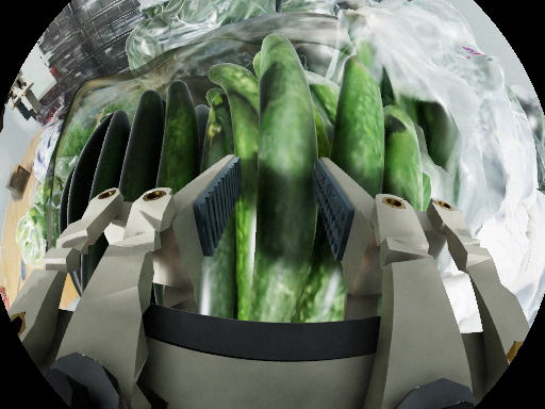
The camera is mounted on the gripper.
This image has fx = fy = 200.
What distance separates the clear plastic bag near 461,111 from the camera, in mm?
Approximately 72 millimeters.
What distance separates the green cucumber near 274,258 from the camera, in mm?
Approximately 105 millimeters.
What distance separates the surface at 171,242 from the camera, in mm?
Approximately 41 millimeters.
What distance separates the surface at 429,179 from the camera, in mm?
Approximately 115 millimeters.
